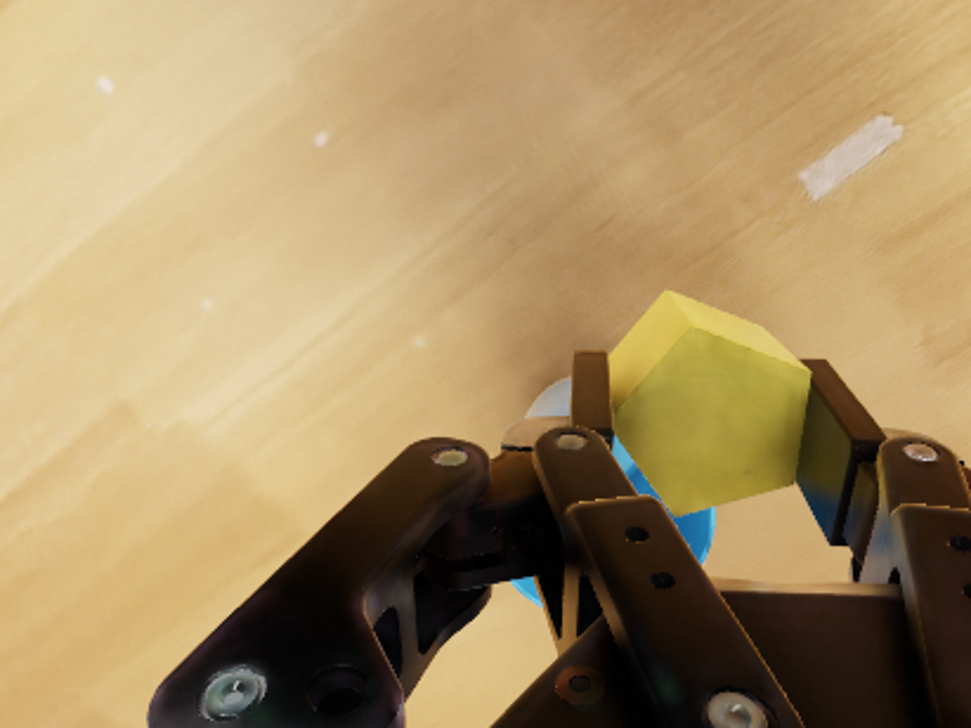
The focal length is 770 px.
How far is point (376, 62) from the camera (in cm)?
29.0
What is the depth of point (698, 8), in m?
0.28
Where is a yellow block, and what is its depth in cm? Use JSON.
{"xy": [719, 426], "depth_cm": 15.0}
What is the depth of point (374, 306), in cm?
32.1
